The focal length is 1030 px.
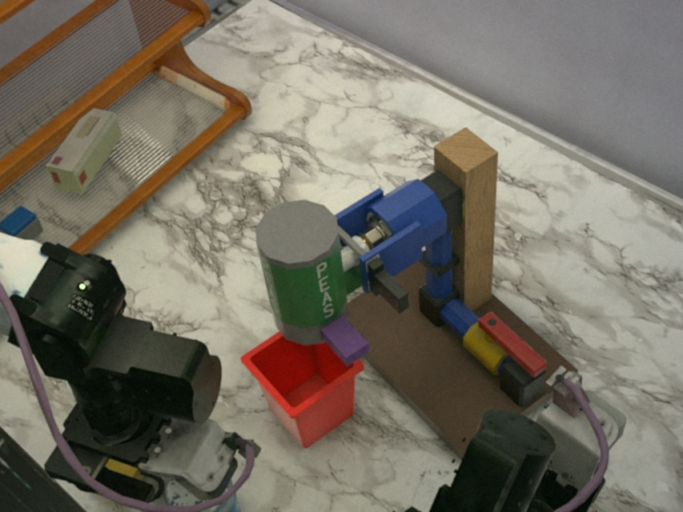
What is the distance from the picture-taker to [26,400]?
44.25 inches

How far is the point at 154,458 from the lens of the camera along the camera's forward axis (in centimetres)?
88.7

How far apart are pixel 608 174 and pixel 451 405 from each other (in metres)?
0.40

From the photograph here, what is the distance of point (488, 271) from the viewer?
1092 millimetres

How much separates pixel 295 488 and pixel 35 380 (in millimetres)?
375

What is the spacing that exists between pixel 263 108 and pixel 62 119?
1.019 feet

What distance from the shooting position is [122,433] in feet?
2.67

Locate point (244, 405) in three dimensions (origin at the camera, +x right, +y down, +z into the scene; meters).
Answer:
(-0.103, 0.159, 1.097)

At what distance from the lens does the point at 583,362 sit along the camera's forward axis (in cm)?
109.5

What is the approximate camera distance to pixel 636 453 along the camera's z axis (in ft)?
3.35

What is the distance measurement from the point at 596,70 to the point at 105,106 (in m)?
0.64

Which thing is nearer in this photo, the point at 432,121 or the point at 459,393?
the point at 459,393

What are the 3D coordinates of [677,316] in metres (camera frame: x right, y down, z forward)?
(0.366, 0.066, 1.122)

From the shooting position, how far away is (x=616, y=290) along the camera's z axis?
3.776ft

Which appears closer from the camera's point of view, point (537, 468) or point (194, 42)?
point (537, 468)

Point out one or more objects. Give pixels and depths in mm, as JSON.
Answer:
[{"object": "tin", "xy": [293, 239], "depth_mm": 879}, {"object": "pale green box", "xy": [90, 132], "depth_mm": 1298}]

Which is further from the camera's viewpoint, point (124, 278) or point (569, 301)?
point (124, 278)

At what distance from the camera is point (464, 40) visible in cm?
131.7
